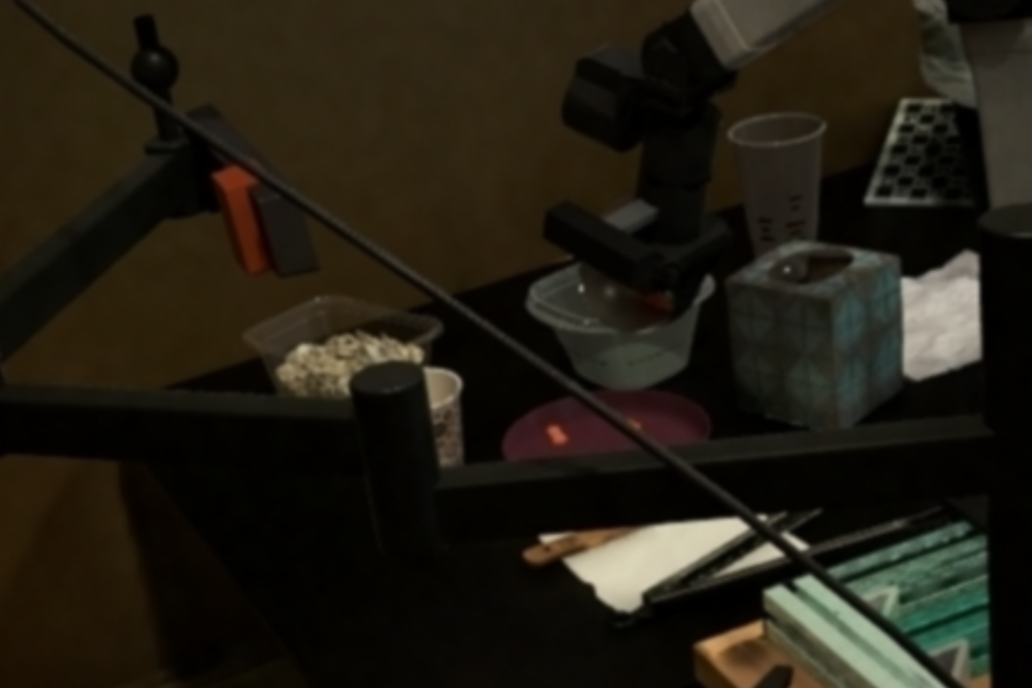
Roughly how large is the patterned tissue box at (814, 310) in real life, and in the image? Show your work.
Physical span ≈ 17.2 cm
Edges: (814, 243), (814, 428)
Span in pixels = 428 - 243 = 185 px
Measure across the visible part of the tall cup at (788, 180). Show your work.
Physical span ≈ 8.2 cm
Edges: (741, 191), (820, 174)
Span in pixels = sqrt((820 - 741)^2 + (191 - 174)^2) = 81 px
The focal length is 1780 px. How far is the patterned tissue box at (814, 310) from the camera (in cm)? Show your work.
Depth = focal length * physical span / span in pixels = 1780 * 17.2 / 185 = 165.5 cm
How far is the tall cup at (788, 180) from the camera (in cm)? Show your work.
Depth = focal length * physical span / span in pixels = 1780 * 8.2 / 81 = 180.2 cm
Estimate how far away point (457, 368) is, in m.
1.829
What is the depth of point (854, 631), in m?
1.139
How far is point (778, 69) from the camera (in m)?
2.106
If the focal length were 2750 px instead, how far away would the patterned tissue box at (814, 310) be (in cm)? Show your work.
Depth = focal length * physical span / span in pixels = 2750 * 17.2 / 185 = 255.7 cm
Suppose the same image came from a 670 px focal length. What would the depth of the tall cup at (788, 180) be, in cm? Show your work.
Depth = focal length * physical span / span in pixels = 670 * 8.2 / 81 = 67.8 cm
